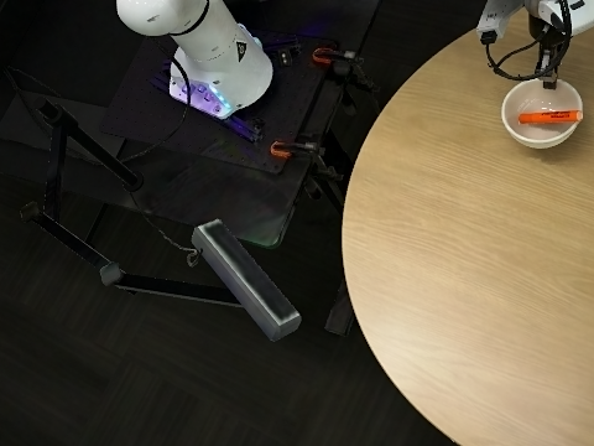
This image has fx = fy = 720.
**how far the spot at pixel (140,273) from the spot at pixel (135,130)
[feet] Round it. Just the number.**
3

**Seen from the camera, which is farther off, the spot at pixel (524,367) or the spot at pixel (301,113)?**
spot at pixel (301,113)

**Estimate depth: the orange marker at (542,118). [feet] Round it. Just the number.**
4

